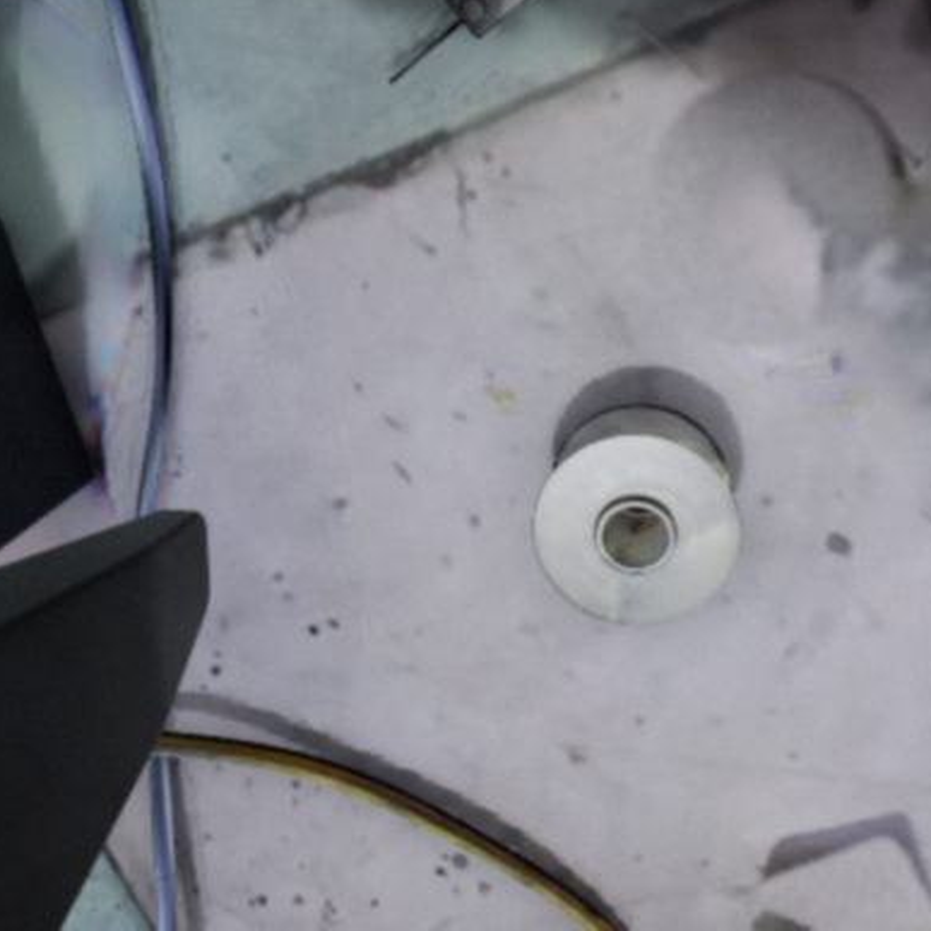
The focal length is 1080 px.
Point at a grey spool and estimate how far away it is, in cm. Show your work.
Position in the image: (602, 535)
Edge pixels: (636, 404), (636, 625)
Span in the image = 625 − 404 = 221 px
Physical span ≈ 5.5 cm
Distance from the camera = focal length × physical span / span in the image = 1080 × 5.5 / 221 = 26.9 cm
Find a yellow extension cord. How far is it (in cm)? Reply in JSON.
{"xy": [518, 869], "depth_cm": 30.7}
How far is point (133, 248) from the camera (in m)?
0.280
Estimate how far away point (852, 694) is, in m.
0.293
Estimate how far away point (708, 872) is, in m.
0.313
